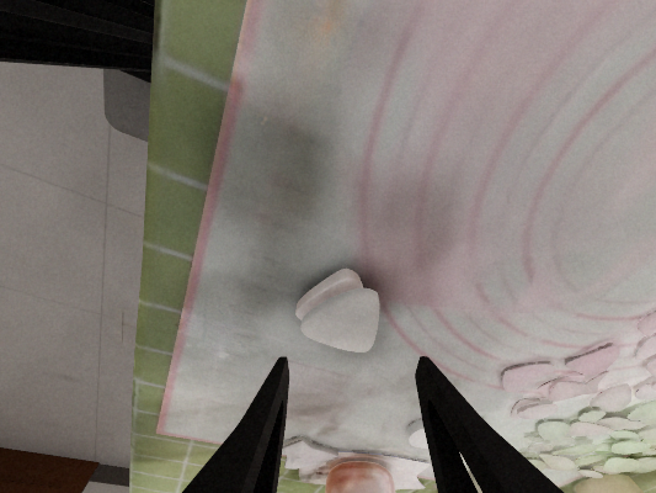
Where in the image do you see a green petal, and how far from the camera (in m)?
[635,446], 0.221 m

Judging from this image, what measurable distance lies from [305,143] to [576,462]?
365 mm

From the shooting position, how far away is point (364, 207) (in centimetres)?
11.9

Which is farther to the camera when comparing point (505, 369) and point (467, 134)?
point (505, 369)

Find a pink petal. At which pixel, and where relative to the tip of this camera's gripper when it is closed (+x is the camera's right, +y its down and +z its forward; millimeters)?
[518, 382], offset (120, 44, 70)

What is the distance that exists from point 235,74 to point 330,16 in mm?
37

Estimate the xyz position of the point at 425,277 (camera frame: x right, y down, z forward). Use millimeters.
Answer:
(50, 16, 139)

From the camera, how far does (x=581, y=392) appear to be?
186mm

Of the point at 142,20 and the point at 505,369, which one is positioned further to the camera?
the point at 142,20

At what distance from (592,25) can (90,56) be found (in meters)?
0.46

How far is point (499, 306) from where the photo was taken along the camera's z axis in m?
0.15

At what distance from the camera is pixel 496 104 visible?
0.10 metres

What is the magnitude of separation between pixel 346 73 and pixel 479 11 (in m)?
0.04

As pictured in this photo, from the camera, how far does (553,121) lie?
0.328 ft

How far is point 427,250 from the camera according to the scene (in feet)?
0.43

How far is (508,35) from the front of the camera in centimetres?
8.7

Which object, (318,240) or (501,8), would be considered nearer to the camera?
(501,8)

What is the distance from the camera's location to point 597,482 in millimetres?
266

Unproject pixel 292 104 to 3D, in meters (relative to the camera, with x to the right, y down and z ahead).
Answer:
(-0.013, -0.052, 0.098)
